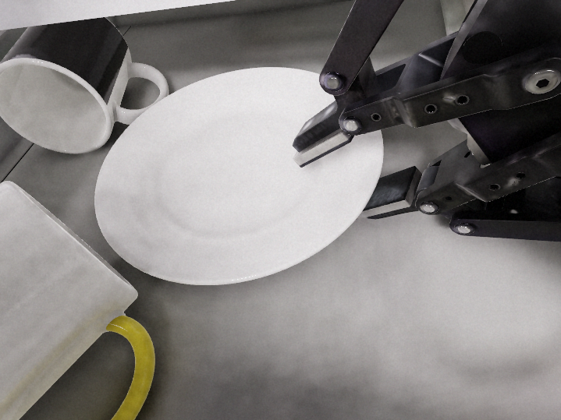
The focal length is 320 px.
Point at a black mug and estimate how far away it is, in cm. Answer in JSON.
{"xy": [86, 77], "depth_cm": 22.6}
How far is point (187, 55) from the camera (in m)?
0.34
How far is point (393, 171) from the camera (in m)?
0.20
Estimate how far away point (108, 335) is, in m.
0.17
